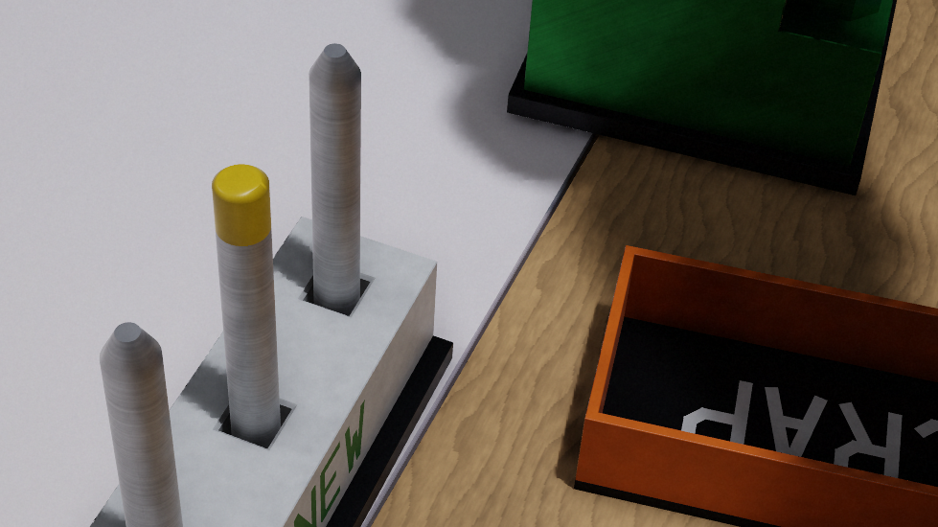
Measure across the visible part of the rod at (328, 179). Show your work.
Physical size ≈ 1.2 cm
Opposite edges: (311, 179), (360, 179)
Size in the image = 360 - 311 = 49 px
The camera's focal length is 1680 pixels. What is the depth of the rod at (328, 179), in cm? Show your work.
Depth = focal length · physical size / size in the image = 1680 · 1.2 / 49 = 41.1 cm
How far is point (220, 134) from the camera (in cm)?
53.2
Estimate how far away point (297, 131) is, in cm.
53.4
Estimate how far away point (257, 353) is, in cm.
38.1
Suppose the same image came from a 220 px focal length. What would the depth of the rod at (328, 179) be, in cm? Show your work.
Depth = focal length · physical size / size in the image = 220 · 1.2 / 49 = 5.4 cm
